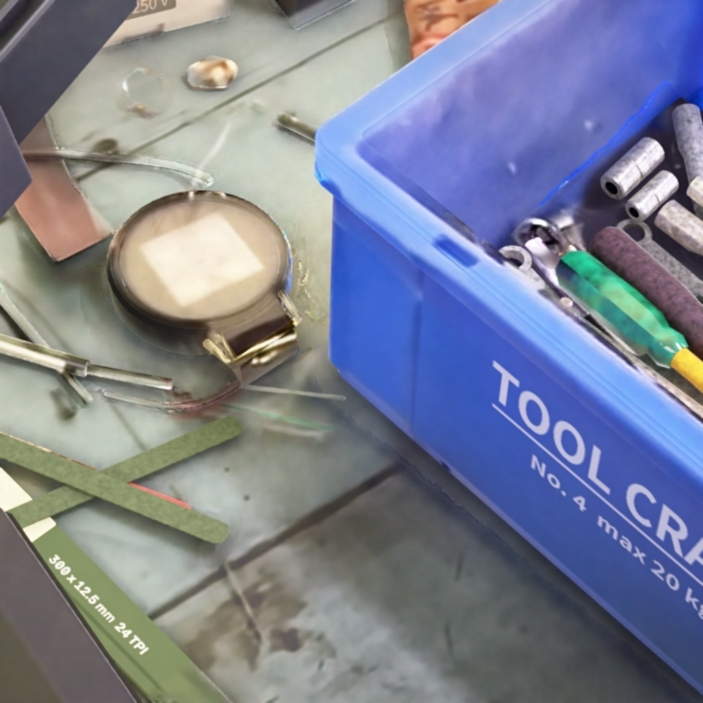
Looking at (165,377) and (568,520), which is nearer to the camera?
(568,520)

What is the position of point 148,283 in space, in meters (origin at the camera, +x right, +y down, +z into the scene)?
(-0.102, -0.034, 1.236)

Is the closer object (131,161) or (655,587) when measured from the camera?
(655,587)

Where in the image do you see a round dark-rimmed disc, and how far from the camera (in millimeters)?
(205, 299), 1231 millimeters

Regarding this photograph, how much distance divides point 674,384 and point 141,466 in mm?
263

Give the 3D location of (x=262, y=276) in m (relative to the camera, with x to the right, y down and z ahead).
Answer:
(-0.045, -0.038, 1.241)

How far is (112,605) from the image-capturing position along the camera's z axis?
3.770ft

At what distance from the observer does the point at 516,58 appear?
1158 mm

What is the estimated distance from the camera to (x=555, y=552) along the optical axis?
115.4 cm

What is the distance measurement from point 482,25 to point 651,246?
0.186 meters

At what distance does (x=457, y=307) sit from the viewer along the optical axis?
3.583ft

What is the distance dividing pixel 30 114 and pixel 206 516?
0.811 feet

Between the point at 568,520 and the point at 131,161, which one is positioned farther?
the point at 131,161

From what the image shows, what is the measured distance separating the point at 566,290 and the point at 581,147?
0.088 m

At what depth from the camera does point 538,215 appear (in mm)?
1279

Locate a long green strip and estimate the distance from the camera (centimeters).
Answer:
(217, 532), 116.5 centimeters

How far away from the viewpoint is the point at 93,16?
40.02 inches

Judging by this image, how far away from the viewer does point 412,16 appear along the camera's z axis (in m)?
1.352

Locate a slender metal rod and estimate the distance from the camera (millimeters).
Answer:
(48, 360), 1227 millimeters

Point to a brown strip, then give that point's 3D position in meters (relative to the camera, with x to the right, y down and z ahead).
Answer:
[62,228], at (-0.150, -0.064, 1.282)

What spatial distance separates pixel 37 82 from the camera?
3.277 ft
